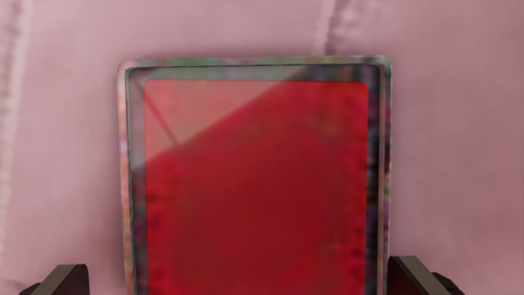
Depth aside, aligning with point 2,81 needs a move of seven centimetres left and six centimetres up.
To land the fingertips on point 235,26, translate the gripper zero centimetres left, eight centimetres up and two centimetres forward.
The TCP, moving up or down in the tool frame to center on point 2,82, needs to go six centimetres up.
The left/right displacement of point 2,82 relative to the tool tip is seven centimetres left.
